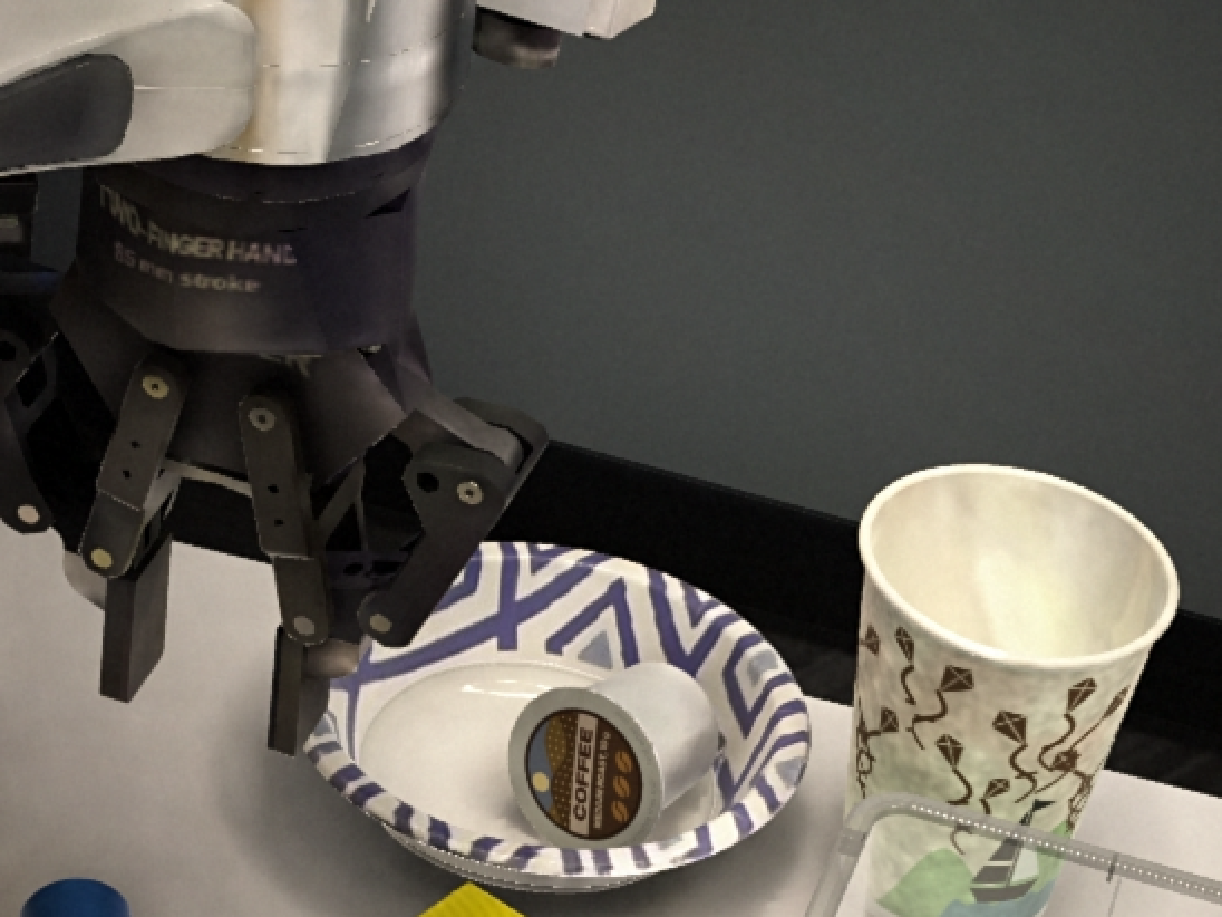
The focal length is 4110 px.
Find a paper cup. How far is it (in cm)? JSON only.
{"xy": [995, 581], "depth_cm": 116.6}
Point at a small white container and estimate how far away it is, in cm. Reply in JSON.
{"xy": [578, 750], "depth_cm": 114.7}
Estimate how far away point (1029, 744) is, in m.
1.103
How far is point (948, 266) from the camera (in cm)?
230.8
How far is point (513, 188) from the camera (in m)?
2.348
